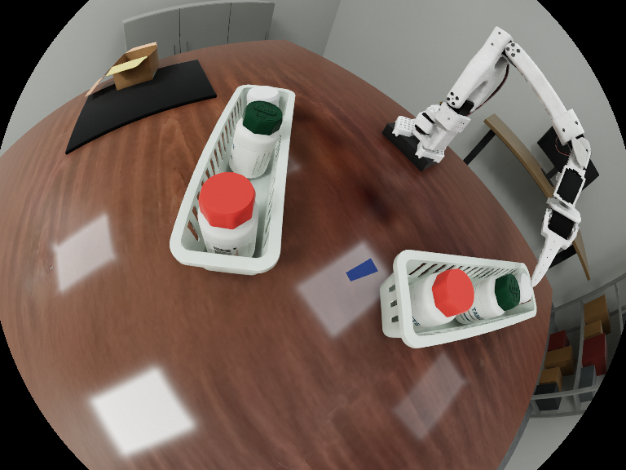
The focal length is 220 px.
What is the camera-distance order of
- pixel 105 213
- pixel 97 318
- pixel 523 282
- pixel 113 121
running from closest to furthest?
pixel 97 318 → pixel 105 213 → pixel 523 282 → pixel 113 121

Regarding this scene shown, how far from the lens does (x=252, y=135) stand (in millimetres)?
185

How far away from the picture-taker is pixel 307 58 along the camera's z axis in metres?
0.496

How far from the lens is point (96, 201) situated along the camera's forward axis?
17.9 cm

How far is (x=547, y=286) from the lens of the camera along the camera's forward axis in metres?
0.316

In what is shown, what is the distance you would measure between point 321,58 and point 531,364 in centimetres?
89.2

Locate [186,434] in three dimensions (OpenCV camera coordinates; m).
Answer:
(-0.105, 0.165, 0.111)

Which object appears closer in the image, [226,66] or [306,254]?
[306,254]

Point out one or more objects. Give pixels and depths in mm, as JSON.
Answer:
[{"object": "black mat", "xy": [187, 77], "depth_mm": 327}, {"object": "green capped pill bottle", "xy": [257, 157], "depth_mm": 208}, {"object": "cardboard box", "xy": [145, 69], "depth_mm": 278}]

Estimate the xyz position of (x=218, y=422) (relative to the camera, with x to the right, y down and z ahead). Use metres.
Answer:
(-0.077, 0.152, 0.125)

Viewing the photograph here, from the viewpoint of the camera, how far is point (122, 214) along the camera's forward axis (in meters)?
0.184

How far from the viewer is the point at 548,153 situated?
101.0 cm

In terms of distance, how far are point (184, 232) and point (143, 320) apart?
0.096 metres

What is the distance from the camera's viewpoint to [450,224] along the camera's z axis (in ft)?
0.964

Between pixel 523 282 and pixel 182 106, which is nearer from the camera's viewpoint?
pixel 523 282

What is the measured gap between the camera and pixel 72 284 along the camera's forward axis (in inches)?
5.20

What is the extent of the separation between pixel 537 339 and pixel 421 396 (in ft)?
1.081
